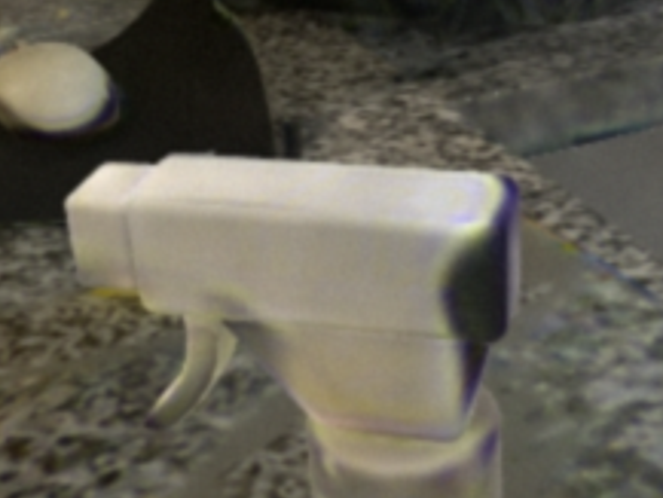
**is point (468, 212) nearer to camera compared to the white computer mouse seen at (62, 74)**
Yes.

**is point (572, 132) nearer to camera compared to point (438, 181)**
No.

**is point (407, 325) nearer to camera compared to point (65, 154)**
Yes.

